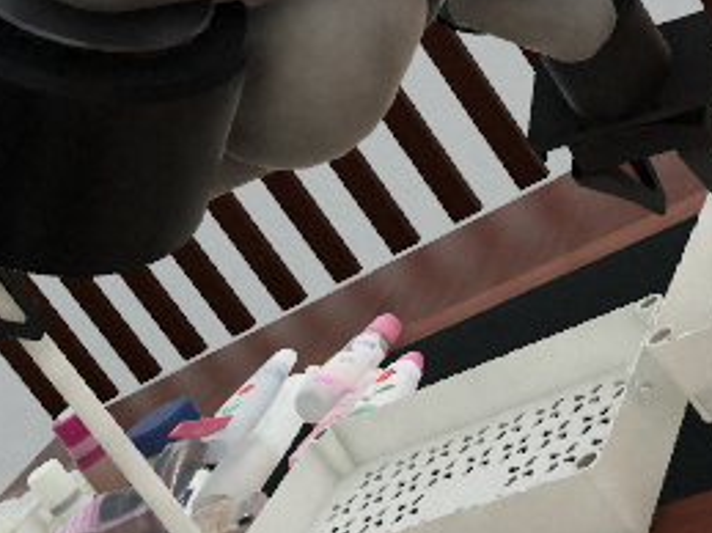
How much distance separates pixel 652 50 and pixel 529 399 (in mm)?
364

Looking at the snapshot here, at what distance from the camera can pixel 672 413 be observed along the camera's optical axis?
2.540 ft

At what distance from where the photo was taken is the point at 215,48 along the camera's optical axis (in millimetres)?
310

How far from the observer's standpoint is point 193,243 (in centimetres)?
215.9

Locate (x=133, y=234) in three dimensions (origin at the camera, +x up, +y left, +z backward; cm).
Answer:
(0.8, 5.7, -32.0)

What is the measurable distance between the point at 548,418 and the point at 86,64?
0.63 m

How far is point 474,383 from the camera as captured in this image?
92.3 cm

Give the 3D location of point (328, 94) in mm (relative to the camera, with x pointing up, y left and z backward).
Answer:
(48, 8, -349)

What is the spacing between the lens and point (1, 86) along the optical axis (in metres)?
0.28

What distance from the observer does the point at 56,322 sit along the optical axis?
236.2 cm

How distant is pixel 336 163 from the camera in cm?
196.3

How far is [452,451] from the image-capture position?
92.1 cm
